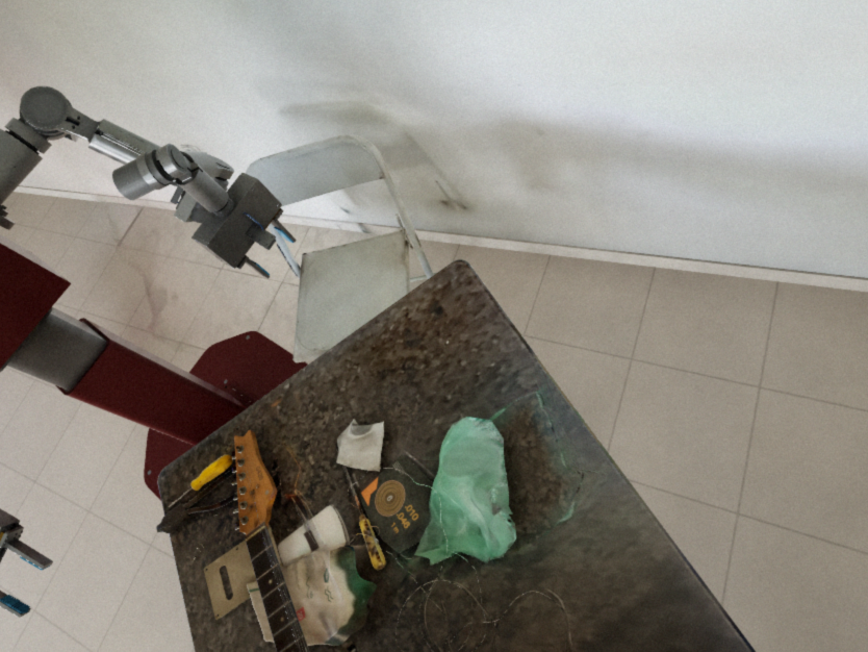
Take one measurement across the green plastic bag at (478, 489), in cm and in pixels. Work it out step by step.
True size ≈ 19.1 cm
Edges: (463, 552), (495, 426)
Size in pixels = √((495 - 463)² + (552 - 426)²) = 130 px
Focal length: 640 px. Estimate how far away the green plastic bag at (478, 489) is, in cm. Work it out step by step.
Distance from the camera = focal length · true size / size in pixels = 640 · 19.1 / 130 = 94.0 cm
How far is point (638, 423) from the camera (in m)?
1.713
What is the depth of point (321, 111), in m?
1.773
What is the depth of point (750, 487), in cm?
154.6
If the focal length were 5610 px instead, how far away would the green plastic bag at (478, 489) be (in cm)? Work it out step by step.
Distance from the camera = focal length · true size / size in pixels = 5610 · 19.1 / 130 = 824.2 cm
